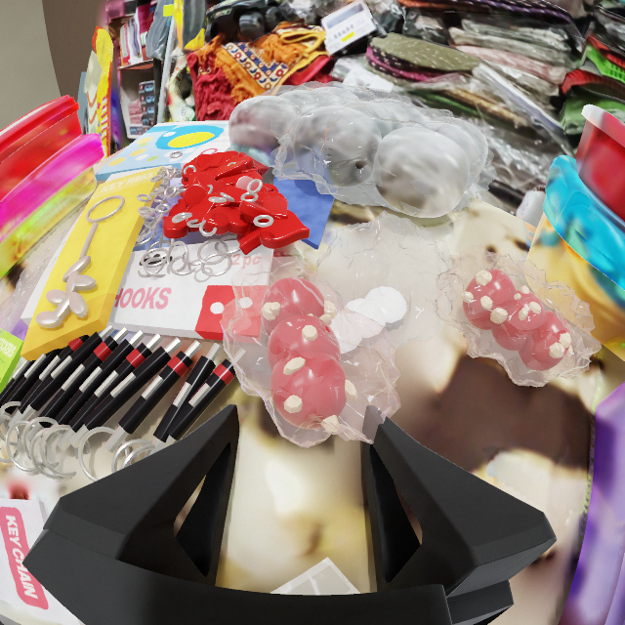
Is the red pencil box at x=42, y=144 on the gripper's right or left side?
left
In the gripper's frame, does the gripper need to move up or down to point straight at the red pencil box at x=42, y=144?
up
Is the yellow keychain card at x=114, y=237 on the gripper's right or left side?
left
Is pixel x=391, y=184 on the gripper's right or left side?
right
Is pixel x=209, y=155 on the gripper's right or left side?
left
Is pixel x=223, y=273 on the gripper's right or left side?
left
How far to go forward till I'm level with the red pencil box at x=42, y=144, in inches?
4
